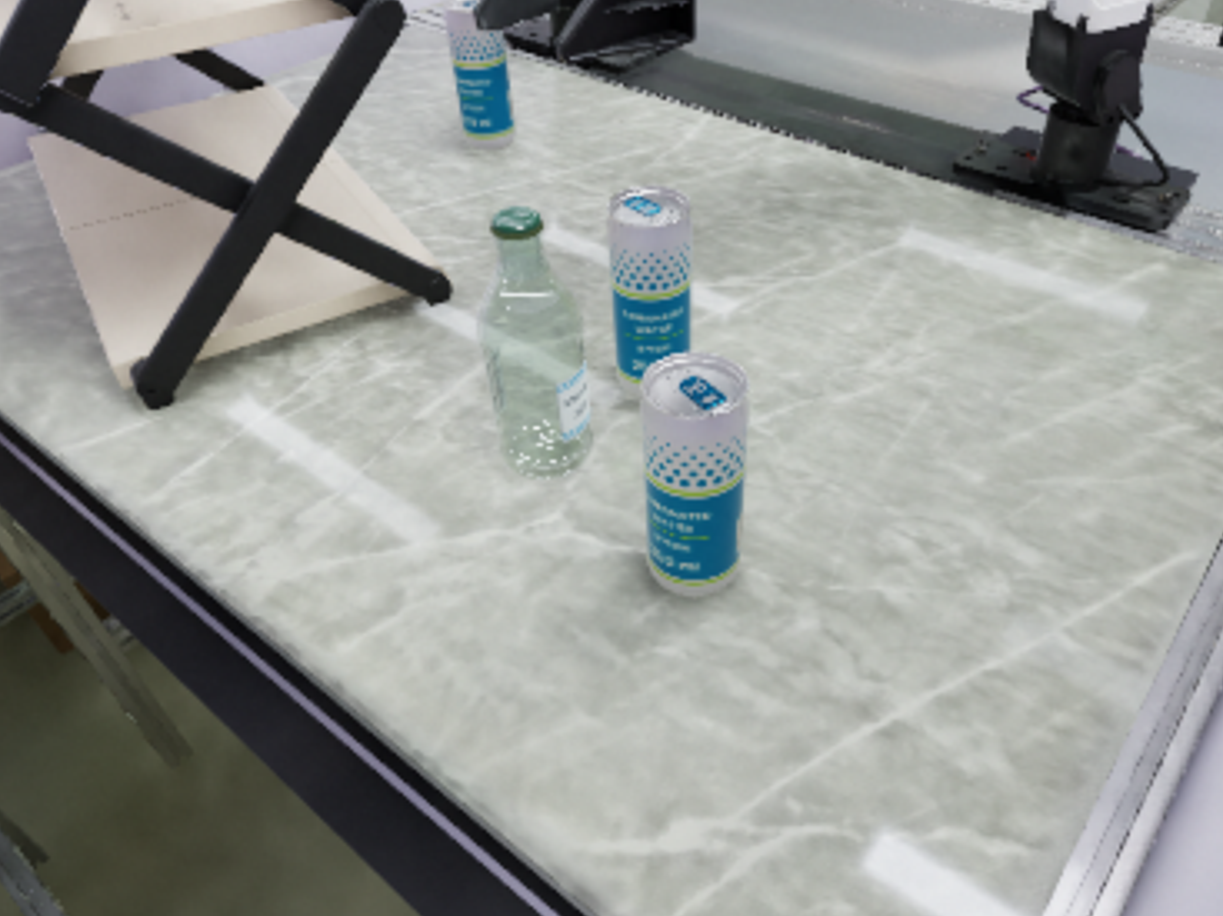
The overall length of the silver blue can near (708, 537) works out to 13.5 centimetres.
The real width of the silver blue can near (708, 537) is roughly 5.2 centimetres.
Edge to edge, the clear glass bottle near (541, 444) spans 5.8 centimetres.
